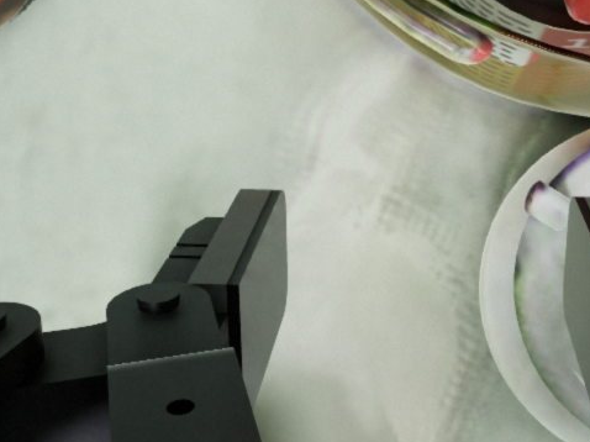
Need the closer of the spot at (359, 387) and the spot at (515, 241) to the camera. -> spot at (515, 241)
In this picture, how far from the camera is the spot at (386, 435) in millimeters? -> 338
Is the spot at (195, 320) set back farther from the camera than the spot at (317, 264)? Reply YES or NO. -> NO
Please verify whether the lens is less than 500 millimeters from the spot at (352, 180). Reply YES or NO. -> YES
